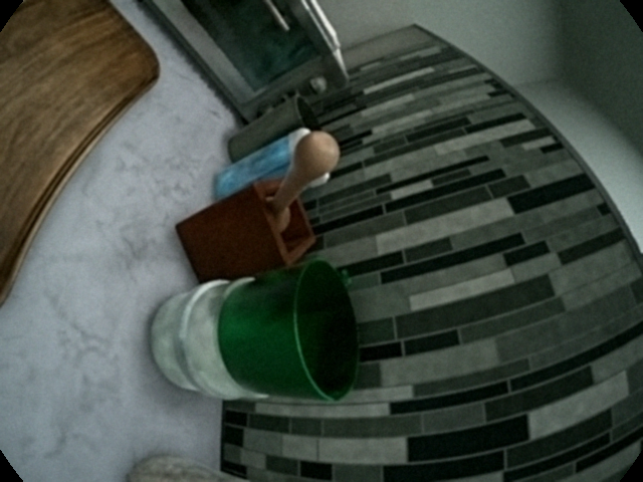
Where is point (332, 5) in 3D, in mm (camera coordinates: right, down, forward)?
(32, -706, 569)

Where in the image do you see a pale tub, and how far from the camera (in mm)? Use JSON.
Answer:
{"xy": [198, 369], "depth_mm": 173}

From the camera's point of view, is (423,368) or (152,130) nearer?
(423,368)

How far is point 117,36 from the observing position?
0.648 ft

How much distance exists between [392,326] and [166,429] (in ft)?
0.79

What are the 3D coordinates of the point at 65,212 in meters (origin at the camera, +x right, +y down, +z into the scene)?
(-0.223, -0.025, 0.152)

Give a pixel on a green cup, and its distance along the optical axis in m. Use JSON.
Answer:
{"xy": [288, 332], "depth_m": 0.141}

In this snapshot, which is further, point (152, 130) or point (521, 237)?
point (152, 130)

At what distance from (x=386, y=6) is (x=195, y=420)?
1.02 m

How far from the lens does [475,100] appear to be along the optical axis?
1.028ft

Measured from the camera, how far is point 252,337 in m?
0.15

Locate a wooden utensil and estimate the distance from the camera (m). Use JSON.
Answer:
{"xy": [303, 167], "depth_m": 0.137}

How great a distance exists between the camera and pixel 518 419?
12.7cm

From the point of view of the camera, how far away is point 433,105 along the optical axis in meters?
0.35

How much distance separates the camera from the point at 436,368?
7.24 inches

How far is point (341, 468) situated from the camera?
0.17 metres

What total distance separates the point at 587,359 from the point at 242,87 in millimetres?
569

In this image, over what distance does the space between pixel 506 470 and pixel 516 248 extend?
0.19 metres

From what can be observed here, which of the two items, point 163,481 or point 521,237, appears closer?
point 163,481

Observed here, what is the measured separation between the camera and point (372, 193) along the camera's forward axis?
0.32m
